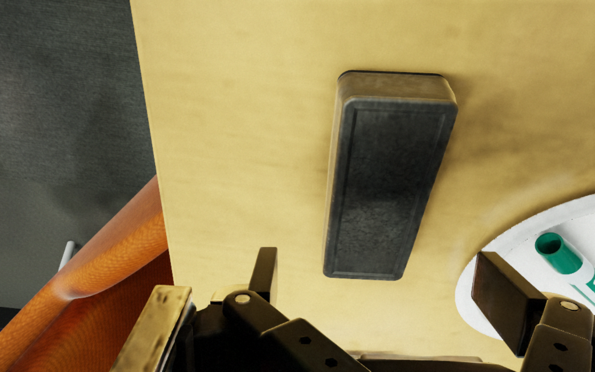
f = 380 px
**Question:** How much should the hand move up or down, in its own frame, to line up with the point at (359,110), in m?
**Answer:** up by 0.06 m

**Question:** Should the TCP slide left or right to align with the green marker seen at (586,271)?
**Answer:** right

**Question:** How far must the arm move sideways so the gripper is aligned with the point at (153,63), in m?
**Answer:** left by 0.10 m

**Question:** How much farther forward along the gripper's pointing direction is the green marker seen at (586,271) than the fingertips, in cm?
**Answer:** 5 cm

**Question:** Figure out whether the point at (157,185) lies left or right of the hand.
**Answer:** left

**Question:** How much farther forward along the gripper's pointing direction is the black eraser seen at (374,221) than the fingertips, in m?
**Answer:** 0.04 m

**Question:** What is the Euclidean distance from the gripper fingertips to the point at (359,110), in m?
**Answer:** 0.07 m

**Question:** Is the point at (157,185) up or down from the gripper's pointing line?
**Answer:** down

